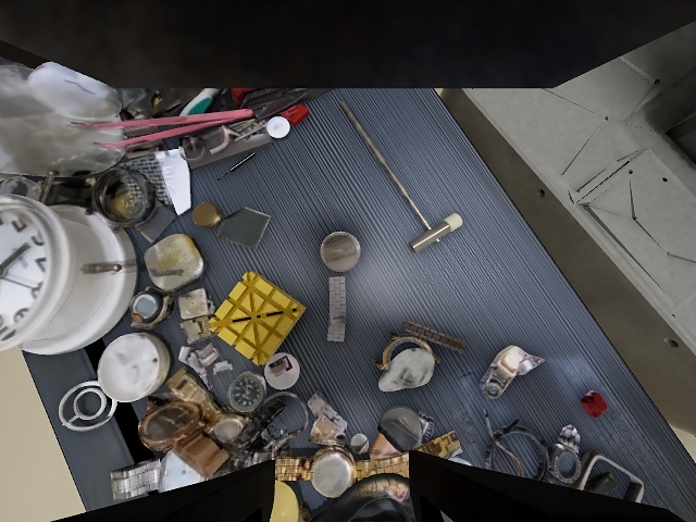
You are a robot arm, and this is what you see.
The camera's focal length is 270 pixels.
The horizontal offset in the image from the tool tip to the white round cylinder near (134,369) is 153 millimetres left.
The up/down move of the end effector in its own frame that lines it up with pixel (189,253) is 99 millimetres up.
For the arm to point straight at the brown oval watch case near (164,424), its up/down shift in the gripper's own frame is 21 millimetres down.
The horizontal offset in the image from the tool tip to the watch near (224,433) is 86 millimetres left.
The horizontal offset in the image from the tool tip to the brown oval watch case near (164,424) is 122 millimetres left.
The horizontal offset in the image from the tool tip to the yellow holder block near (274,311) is 53 millimetres left.
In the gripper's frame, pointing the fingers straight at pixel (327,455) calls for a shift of 12 millimetres left and 45 millimetres down.
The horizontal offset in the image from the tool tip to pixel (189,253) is 123 millimetres left.
